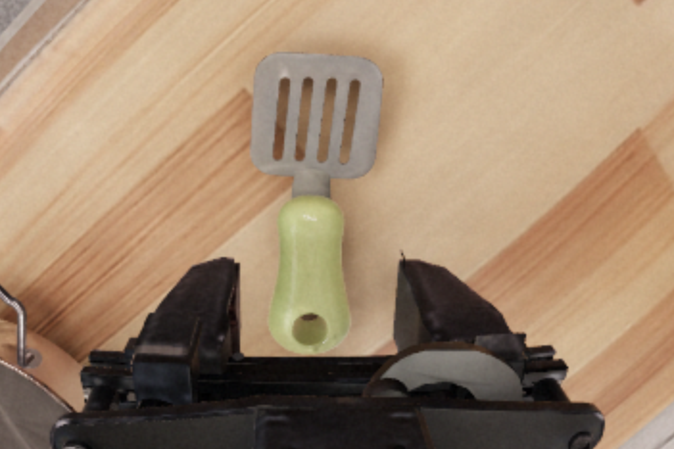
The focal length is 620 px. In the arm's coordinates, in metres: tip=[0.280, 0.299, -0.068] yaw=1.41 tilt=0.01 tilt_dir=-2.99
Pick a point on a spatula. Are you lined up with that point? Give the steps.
Spatula: pixel (313, 229)
Going straight down, the gripper lands at: (319, 282)
Error right in the picture ≈ -0.001 m
Error up in the picture ≈ 0.015 m
Picture right, in the arm's axes = (cos(yaw), sin(yaw)) = (cos(1.41), sin(1.41)) = (0.160, 0.987)
Picture up, in the arm's axes = (-sin(yaw), cos(yaw)) = (-0.987, 0.160)
Move = error right · picture right + error up · picture up = -0.001 · (0.160, 0.987) + 0.015 · (-0.987, 0.160) = (-0.015, 0.001) m
Goal = tip + move = (0.280, 0.299) + (-0.015, 0.001) = (0.265, 0.300) m
Distance to move = √((-0.015)² + 0.001²) = 0.015 m
Lined up (within 0.02 m)? 0.015 < 0.02, so yes
